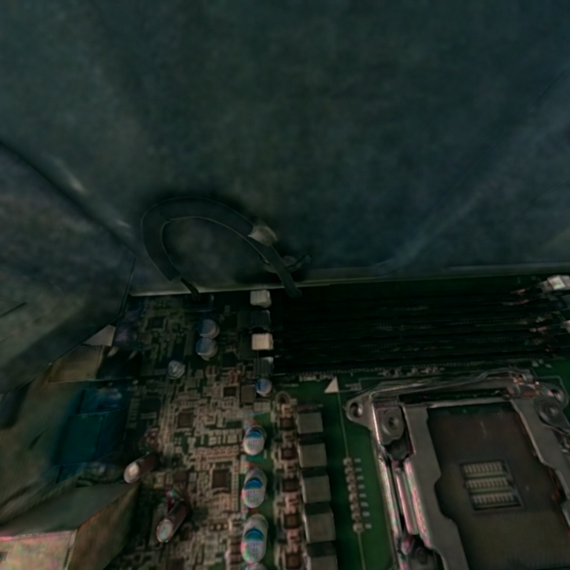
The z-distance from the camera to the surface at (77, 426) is 3 in.
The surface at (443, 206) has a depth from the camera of 3 in.
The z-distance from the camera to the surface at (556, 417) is 3 in.
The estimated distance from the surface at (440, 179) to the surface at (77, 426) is 6 in.
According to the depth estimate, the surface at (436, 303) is 5 in from the camera.
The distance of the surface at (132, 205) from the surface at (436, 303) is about 6 in.
